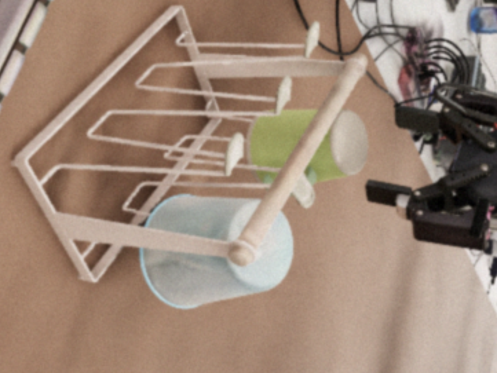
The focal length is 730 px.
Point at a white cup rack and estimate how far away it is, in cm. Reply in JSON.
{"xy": [288, 65], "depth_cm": 64.9}
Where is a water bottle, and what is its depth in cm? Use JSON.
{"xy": [486, 21], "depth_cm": 172.2}
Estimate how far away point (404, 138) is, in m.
1.327
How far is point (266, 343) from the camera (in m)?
0.895
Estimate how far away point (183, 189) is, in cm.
70.6
